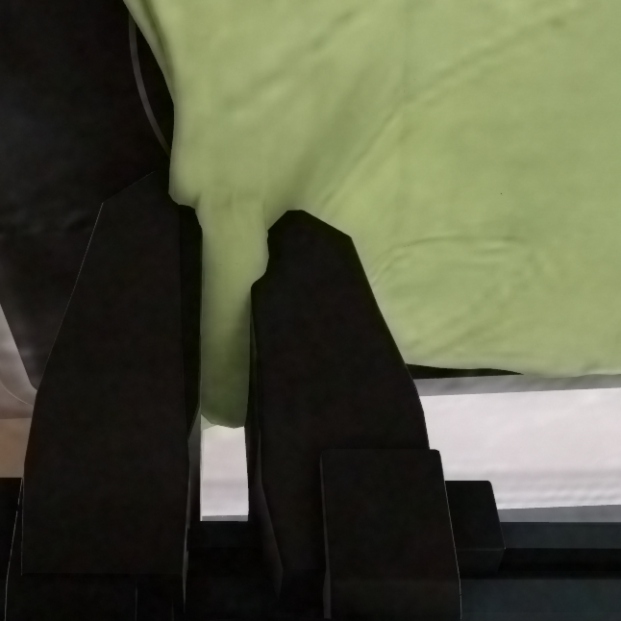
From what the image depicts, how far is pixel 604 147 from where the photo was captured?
0.15 metres

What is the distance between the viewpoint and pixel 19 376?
20.0 cm

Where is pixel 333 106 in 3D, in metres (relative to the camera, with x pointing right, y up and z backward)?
(0.003, 0.024, -0.127)

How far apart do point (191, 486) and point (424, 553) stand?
2.6cm

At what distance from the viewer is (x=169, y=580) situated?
94 millimetres

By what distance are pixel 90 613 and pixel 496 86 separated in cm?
8.5

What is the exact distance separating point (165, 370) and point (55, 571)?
0.87 inches

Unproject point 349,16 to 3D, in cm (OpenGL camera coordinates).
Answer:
(0.5, 3.4, -12.3)

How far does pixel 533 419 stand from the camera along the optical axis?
0.22 m

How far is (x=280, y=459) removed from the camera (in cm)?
10.4

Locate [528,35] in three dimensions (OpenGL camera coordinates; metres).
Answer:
(0.027, 0.035, -0.136)

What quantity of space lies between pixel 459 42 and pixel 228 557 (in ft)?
0.23

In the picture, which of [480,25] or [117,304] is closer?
[117,304]

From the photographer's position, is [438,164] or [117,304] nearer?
[117,304]

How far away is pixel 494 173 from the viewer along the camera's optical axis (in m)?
0.15

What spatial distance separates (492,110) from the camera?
145mm

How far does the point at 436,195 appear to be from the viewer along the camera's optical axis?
15.6 cm

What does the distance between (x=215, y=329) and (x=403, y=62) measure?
4.3cm

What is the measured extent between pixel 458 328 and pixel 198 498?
0.08 m

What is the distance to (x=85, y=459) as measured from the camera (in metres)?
0.10
